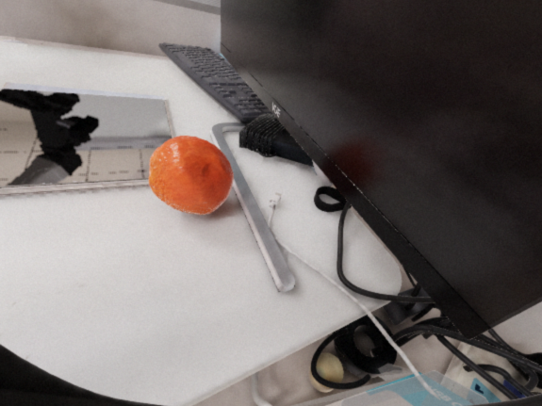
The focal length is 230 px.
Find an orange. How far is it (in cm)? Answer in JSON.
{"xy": [177, 161], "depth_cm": 19.7}
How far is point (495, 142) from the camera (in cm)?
9.8
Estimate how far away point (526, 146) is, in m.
0.090
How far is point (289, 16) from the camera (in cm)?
21.4
